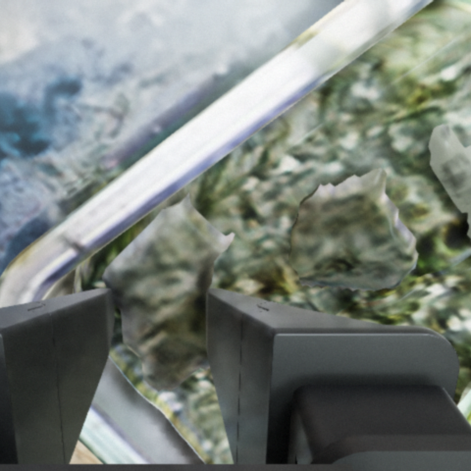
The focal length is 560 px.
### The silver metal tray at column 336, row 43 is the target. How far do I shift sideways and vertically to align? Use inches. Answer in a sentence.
The sideways and vertical offset from the gripper's axis to the silver metal tray at column 336, row 43 is 1.9 inches to the right and 2.7 inches up.

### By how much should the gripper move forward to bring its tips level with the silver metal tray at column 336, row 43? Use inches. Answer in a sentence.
To be level with the silver metal tray at column 336, row 43, the gripper must still advance 0.8 inches.

